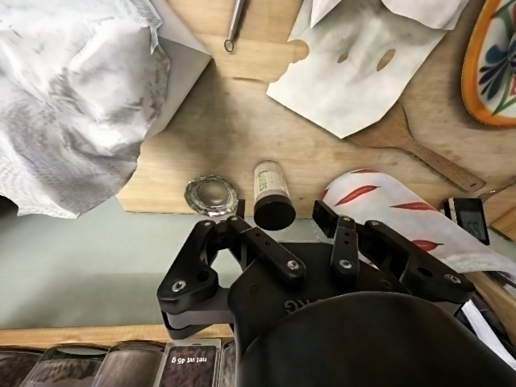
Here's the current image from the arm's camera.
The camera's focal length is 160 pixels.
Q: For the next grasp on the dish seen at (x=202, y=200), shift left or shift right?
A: Looks like left.
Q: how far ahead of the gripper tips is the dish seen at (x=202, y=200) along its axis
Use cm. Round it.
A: Around 11 cm forward.
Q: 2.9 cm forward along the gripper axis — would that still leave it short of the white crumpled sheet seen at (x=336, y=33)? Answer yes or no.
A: Yes
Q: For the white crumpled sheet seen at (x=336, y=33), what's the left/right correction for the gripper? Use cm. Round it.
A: Around 6 cm right.
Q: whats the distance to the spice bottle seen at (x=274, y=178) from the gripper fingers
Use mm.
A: It's 49 mm.
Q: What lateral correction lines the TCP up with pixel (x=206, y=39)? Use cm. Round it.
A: 7 cm left, roughly.
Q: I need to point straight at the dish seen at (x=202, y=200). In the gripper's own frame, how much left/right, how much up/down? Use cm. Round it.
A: Move 12 cm left and 4 cm down.
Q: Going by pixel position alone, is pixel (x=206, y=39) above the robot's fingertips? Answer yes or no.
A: Yes.
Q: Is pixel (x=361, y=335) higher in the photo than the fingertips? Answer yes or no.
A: No.
